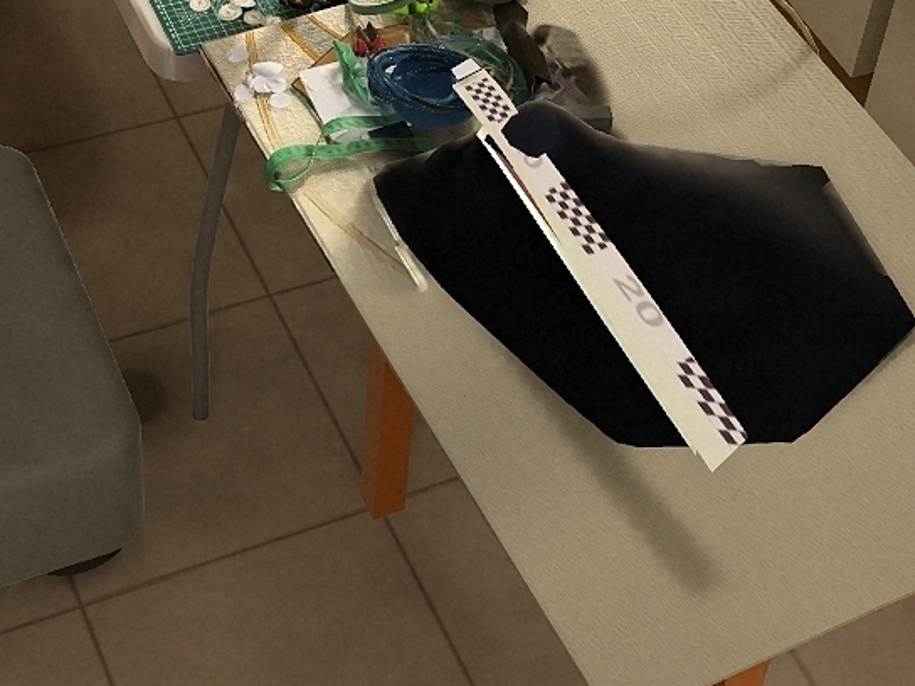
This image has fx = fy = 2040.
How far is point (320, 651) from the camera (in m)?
2.549
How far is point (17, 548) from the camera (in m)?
2.445
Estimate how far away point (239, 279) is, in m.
2.971
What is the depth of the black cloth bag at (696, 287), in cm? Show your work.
Physical size ≈ 49.4 cm
Edges: (467, 77), (830, 410)
Size in the image = √((830 − 467)² + (410 − 77)²) = 493 px
Depth = focal length × physical size / size in the image = 2040 × 49.4 / 493 = 204.4 cm
